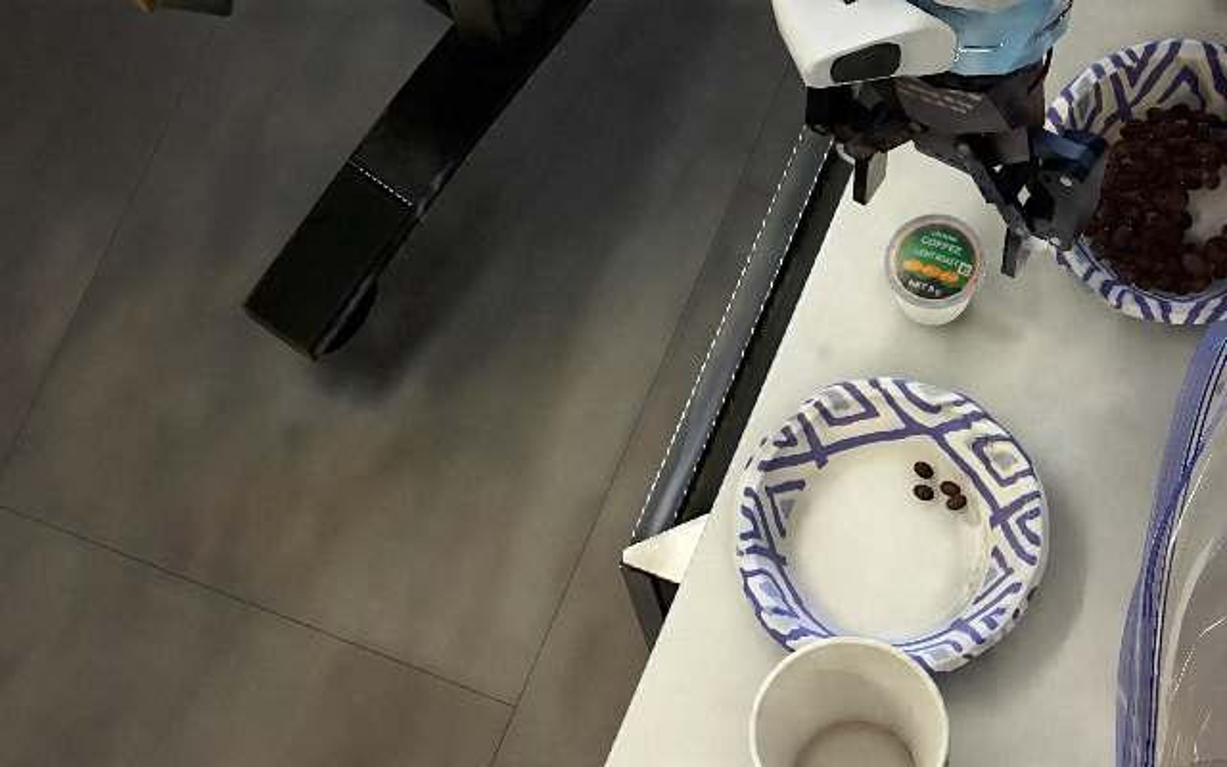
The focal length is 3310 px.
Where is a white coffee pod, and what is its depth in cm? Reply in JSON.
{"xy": [925, 246], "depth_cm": 163.7}
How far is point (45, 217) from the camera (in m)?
2.680
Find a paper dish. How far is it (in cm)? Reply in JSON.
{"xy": [827, 466], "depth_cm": 164.7}
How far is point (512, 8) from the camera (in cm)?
243.6
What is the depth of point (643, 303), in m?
2.607
